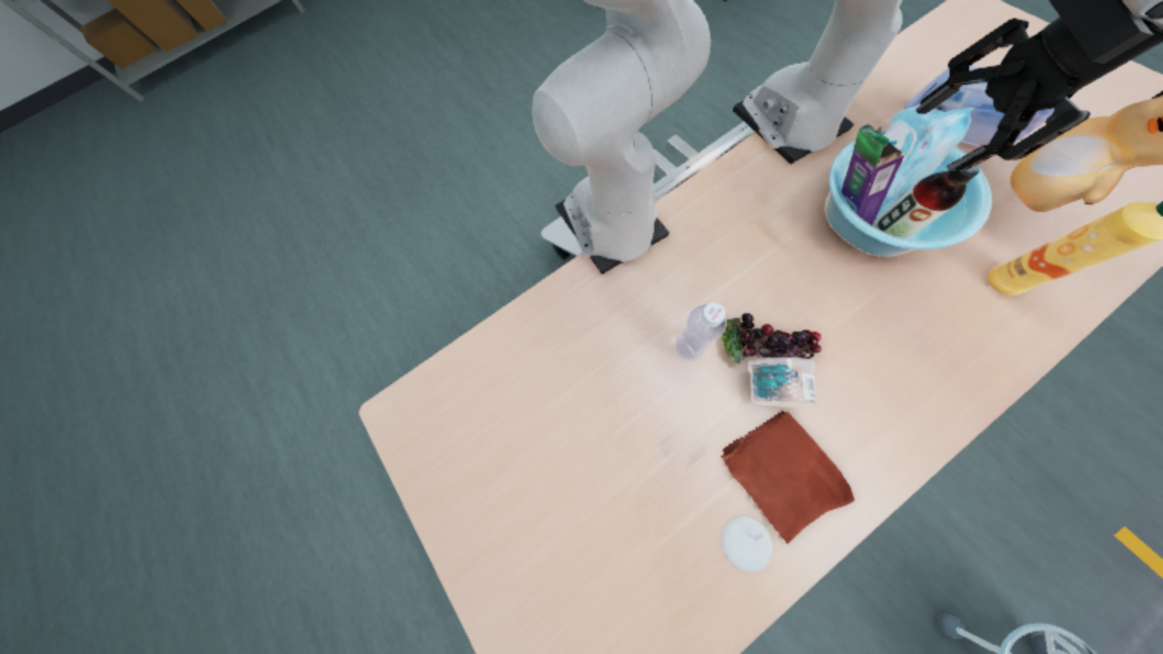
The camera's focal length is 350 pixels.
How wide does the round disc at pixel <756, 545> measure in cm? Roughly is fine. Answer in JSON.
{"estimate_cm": 8}
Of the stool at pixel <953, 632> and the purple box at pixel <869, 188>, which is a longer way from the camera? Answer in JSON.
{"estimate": "stool"}
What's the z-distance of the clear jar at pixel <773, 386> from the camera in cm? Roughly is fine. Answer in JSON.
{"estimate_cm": 56}
